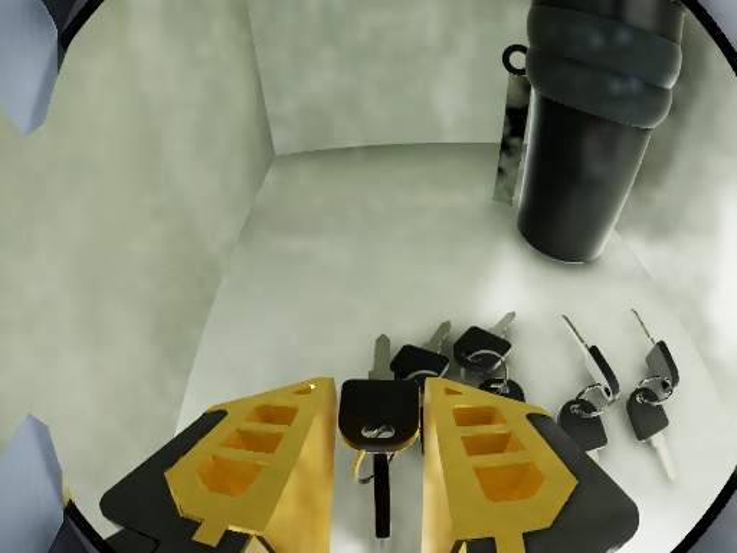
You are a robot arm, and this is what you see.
sideways offset of the black water bottle near [600, 58] from fingertips ... Right 9.2 cm.
remaining stroke from the fingertips to the black water bottle near [600, 58] ... 6.5 cm.
